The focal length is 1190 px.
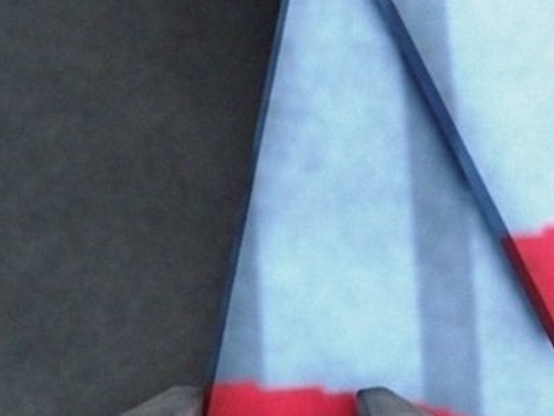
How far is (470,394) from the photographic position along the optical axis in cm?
14.3

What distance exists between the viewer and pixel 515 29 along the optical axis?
0.143 meters

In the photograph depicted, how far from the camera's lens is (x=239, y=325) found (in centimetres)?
14.5

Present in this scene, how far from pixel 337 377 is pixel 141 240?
61 mm

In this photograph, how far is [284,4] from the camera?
150 mm

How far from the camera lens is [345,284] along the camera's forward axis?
0.475 feet

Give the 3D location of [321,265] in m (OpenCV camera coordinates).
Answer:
(0.005, 0.007, 0.145)

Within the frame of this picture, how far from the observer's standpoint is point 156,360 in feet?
0.627

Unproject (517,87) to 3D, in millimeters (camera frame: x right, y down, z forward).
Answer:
(29, -14, 142)

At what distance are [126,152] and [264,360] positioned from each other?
2.55 inches

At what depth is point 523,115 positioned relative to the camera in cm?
14.2

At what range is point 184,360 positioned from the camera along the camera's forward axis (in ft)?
0.625

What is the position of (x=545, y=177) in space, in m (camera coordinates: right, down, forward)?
(0.032, -0.004, 0.141)

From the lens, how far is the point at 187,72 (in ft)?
0.654
